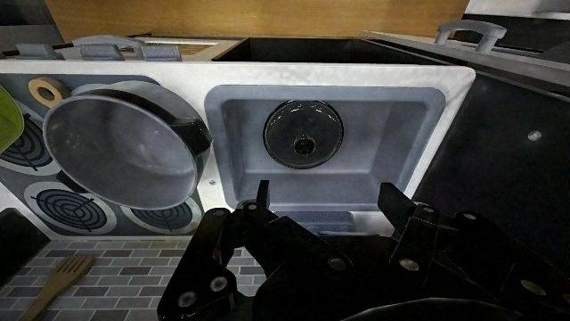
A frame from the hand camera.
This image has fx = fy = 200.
(1) how far till the fingertips are even with the spot at (39, 302)
[millimetres] Number only.
Solution: 39
(2) Could you tell me the side and height adjustment to line the gripper up with the pot at (93, 135)? [millimetres] Number only. Use signs: + is right and up.
Solution: [-230, 33]
(3) Give the distance from the end effector fingertips to the appliance door at (536, 69). [millimetres] Number only.
Solution: 197
(4) Of the black lid at (289, 140) and the wooden utensil at (44, 99), which do my fingertips lie closer to?
Solution: black lid
(5) Is the wooden spatula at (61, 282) less than 500 mm from the gripper's fingertips? (yes/no)
Solution: yes
(6) Gripper frame: the spot at (102, 47)'s up/down offset from the tool axis? [millimetres] Number only. Use signs: + is up.
Solution: 124
(7) In this picture, the spot at (102, 47) is left of the gripper or right?
Solution: left
(8) Does the spot at (179, 97) lie closer than 200 mm to the tips of the claw? (yes/no)
Solution: yes
